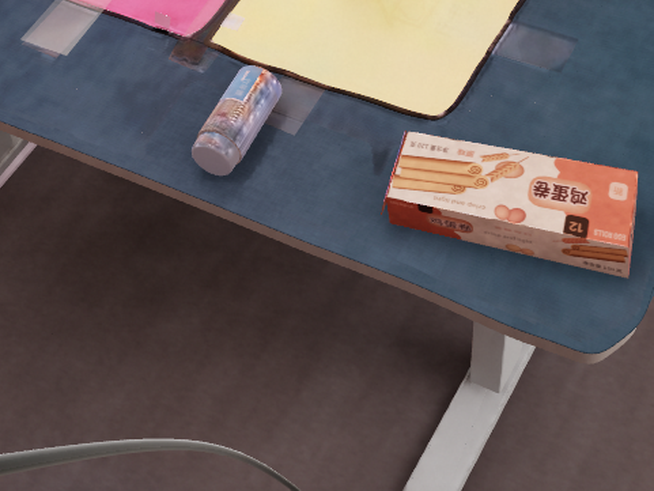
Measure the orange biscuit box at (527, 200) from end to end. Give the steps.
Real size ≈ 22.9 cm
Opposite edges: (393, 169), (633, 225)
Size in the image = sqrt((633 - 393)^2 + (225 - 169)^2) = 246 px
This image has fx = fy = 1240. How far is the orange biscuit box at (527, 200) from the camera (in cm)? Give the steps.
Distance = focal length * real size / size in the image = 1240 * 22.9 / 246 = 115.4 cm
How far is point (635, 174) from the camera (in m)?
1.173
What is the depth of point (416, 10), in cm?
140.7
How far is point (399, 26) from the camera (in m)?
1.395
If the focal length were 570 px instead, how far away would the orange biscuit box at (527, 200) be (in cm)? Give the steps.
Distance = focal length * real size / size in the image = 570 * 22.9 / 246 = 53.1 cm
